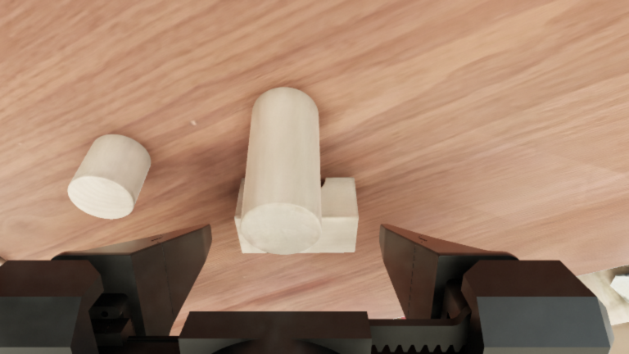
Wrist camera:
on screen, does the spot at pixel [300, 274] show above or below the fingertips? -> Below
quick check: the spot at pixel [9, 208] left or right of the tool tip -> left
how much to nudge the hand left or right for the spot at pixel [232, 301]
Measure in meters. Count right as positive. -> -0.053
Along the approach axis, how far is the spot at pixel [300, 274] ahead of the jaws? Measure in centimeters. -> 5.7
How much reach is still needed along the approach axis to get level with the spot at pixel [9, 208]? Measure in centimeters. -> 2.8
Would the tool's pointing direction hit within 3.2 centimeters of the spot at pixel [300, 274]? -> No
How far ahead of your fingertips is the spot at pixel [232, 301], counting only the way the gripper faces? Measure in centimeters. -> 7.0
